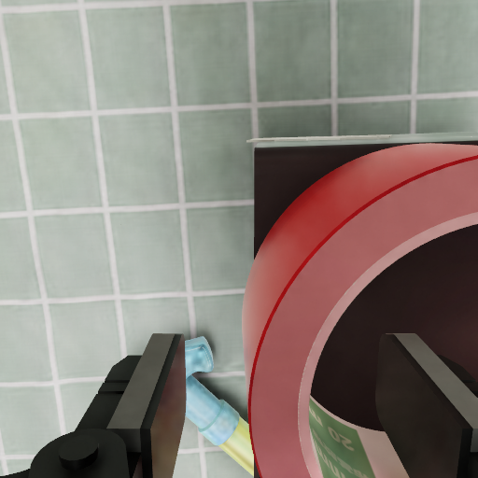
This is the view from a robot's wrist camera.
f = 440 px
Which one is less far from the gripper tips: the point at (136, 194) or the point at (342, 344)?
The point at (342, 344)

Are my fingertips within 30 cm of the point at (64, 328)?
Yes

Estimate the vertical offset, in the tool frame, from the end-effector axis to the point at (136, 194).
2.7 cm up

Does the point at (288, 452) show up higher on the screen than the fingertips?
No

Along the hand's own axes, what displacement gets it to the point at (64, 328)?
10.4 cm left, then 4.6 cm down, then 13.3 cm forward

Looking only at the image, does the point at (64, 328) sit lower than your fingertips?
No

